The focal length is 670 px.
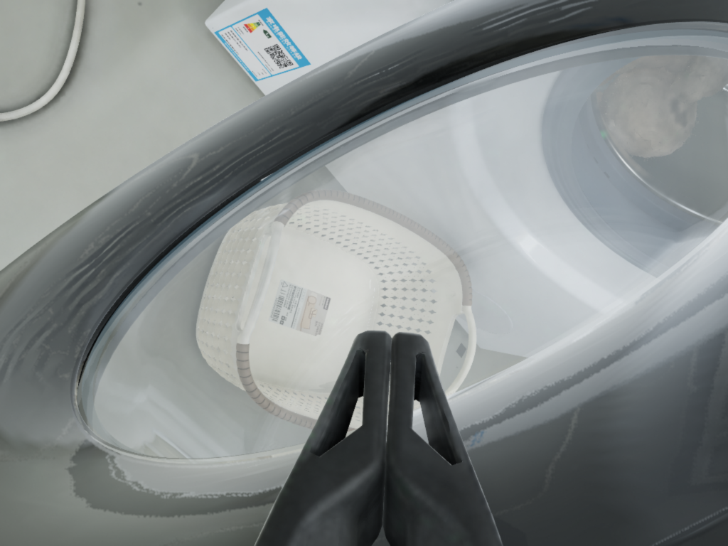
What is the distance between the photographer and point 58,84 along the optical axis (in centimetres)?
63.1

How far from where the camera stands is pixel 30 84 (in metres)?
0.629

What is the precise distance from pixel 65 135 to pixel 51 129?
13mm

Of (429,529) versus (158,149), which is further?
(158,149)

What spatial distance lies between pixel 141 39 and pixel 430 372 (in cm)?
69.8

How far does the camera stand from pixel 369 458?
0.242ft

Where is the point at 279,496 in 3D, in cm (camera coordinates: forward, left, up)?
(6.9, 0.9, -2.3)

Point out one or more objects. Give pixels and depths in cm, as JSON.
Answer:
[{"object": "white power cable", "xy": [28, 108], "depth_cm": 61.7}]

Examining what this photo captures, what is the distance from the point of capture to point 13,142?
0.622 metres

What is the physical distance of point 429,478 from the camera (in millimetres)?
71

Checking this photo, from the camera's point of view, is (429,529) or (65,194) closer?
(429,529)

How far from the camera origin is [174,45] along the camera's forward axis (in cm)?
71.6

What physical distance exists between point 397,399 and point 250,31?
64.6 centimetres

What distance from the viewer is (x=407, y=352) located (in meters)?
0.092

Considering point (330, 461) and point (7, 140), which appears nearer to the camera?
point (330, 461)

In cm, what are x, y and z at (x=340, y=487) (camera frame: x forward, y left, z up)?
(7.0, 0.2, -2.2)

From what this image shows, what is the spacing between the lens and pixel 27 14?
62.4 centimetres
